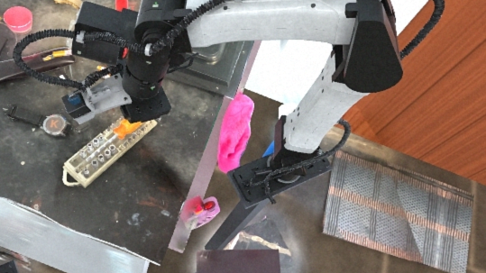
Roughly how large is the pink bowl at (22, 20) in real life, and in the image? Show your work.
Physical span ≈ 6.1 cm
Opposite edges: (18, 6), (18, 34)
Span in pixels = 34 - 6 = 28 px
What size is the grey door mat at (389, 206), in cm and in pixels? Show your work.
Physical span ≈ 61.0 cm
Opposite edges: (329, 187), (470, 232)
Span in pixels = √((470 - 329)² + (232 - 187)²) = 148 px
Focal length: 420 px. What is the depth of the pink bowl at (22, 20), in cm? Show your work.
Depth = focal length × physical span / span in pixels = 420 × 6.1 / 28 = 91.5 cm
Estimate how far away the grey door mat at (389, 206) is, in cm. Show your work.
Depth = focal length × physical span / span in pixels = 420 × 61.0 / 148 = 173.1 cm
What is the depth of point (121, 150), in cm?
80.6
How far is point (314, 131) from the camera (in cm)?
64.3
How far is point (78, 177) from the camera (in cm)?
75.9
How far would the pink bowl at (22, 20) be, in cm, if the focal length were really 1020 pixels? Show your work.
Depth = focal length × physical span / span in pixels = 1020 × 6.1 / 28 = 222.2 cm
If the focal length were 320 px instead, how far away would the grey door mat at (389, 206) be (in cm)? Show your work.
Depth = focal length × physical span / span in pixels = 320 × 61.0 / 148 = 131.9 cm
